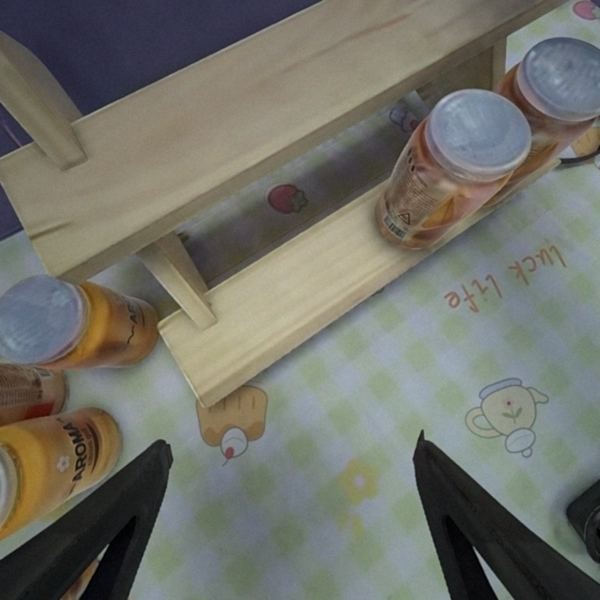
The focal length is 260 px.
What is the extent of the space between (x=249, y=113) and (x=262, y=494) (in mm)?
279

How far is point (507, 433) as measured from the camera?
0.235m

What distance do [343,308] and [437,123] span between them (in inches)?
5.15

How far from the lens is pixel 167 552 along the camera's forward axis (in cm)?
21.1

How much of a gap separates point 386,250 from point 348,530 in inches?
9.31

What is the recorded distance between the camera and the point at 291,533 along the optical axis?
216 mm

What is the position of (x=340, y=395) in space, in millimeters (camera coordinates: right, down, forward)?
(37, 88, 240)

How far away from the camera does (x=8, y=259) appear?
0.263 meters

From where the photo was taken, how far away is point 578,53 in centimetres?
15.5

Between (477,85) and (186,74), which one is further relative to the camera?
(477,85)

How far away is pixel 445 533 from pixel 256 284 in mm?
180

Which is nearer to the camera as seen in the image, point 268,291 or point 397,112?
point 268,291

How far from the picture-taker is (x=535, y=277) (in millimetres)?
268

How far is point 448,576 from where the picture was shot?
7.2 centimetres

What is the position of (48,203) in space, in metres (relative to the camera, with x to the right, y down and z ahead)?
(-0.127, -0.049, 0.132)

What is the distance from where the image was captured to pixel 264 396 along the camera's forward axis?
0.783 ft

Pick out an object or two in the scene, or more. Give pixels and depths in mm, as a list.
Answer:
- orange jar (112, 333): 184 mm
